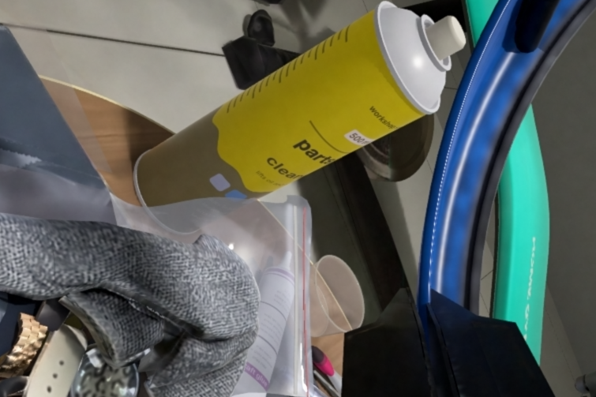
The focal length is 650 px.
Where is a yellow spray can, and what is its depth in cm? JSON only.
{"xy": [228, 156], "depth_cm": 39.7}
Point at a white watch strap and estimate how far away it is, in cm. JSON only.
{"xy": [58, 365], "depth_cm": 31.0}
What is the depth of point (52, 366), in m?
0.307
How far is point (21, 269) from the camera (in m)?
0.284
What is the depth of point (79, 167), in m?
0.357
